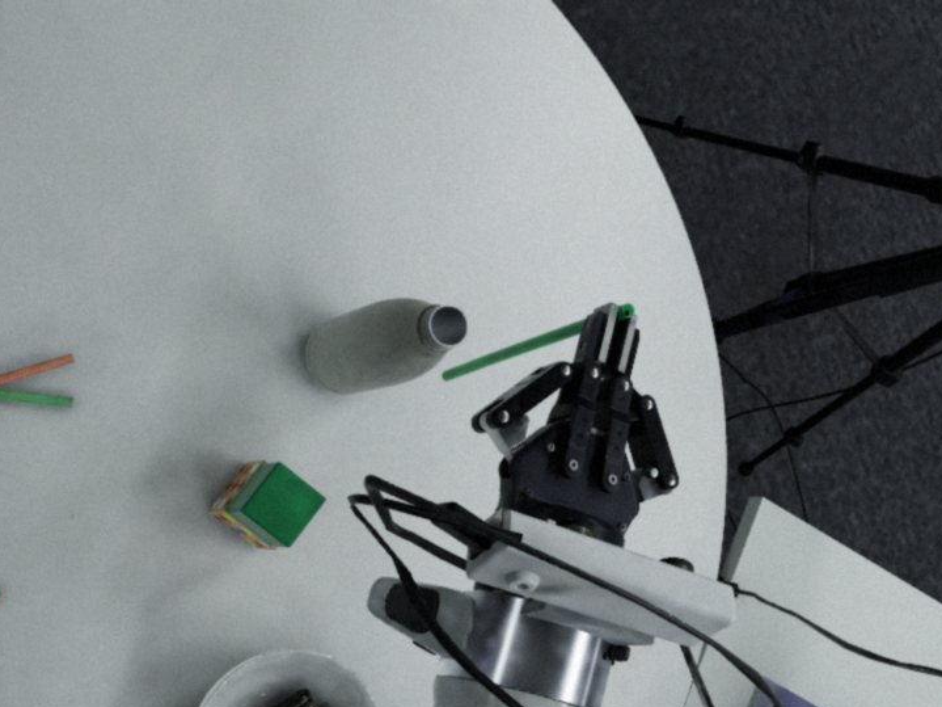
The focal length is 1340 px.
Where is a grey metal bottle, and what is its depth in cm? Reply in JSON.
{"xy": [353, 344], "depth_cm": 107.3}
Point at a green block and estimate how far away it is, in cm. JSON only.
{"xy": [263, 499], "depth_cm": 105.8}
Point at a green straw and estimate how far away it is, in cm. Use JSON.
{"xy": [524, 348], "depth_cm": 86.4}
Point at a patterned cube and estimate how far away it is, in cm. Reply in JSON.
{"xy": [233, 524], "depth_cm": 111.5}
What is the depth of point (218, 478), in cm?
114.1
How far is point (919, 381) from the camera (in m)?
2.60
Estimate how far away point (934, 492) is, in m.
2.60
